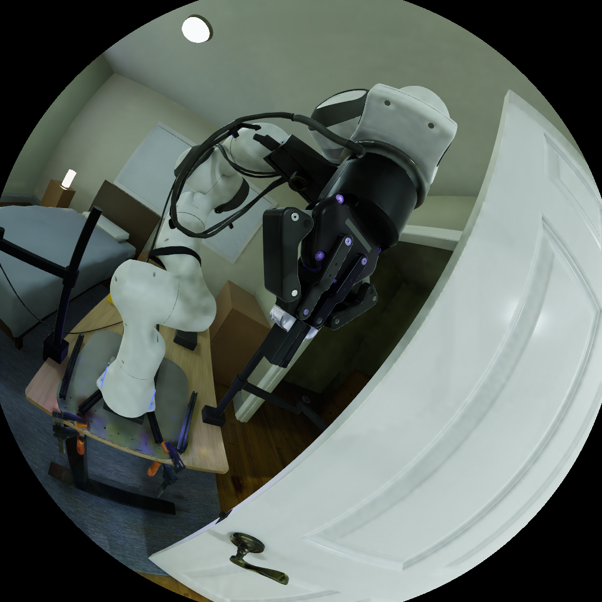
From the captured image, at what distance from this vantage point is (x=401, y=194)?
0.136 metres

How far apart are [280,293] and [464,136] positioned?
128.6 cm

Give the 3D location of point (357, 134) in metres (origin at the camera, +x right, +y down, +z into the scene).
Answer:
(0.045, -0.131, 0.134)

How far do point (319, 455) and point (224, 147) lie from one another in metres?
0.577

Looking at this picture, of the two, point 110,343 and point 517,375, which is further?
point 110,343

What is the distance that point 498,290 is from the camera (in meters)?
0.176

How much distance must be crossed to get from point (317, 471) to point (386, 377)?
141mm

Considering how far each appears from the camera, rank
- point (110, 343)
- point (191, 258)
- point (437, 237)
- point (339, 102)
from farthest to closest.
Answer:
point (437, 237) > point (110, 343) > point (191, 258) > point (339, 102)

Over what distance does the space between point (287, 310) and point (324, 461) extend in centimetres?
18.8

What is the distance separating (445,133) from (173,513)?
1.464 meters

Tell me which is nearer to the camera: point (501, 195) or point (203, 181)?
point (501, 195)

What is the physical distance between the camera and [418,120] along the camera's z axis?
3.58 inches

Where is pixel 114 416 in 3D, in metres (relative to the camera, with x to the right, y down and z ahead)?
(-0.500, 0.311, 0.378)

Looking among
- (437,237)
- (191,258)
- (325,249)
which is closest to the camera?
(325,249)

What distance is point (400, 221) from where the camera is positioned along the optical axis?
14.3 cm

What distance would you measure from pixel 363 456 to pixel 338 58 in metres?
1.520

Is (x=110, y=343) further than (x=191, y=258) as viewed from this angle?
Yes

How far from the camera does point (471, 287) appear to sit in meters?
0.184

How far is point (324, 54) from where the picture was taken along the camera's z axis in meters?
0.633

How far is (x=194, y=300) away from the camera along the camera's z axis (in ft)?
1.352

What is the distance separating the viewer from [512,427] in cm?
15.3

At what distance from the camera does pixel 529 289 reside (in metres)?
0.172

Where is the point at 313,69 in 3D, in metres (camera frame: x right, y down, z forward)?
(0.072, -1.382, 0.780)
